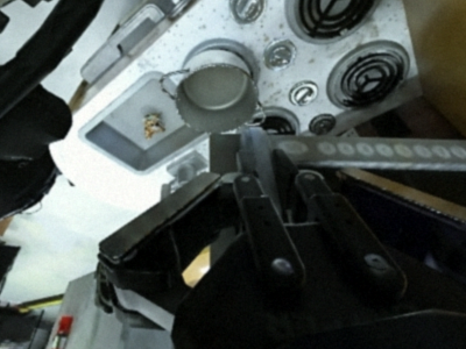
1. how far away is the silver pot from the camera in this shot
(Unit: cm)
~45.3 centimetres.
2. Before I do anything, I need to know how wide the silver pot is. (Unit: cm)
~13.5 centimetres.
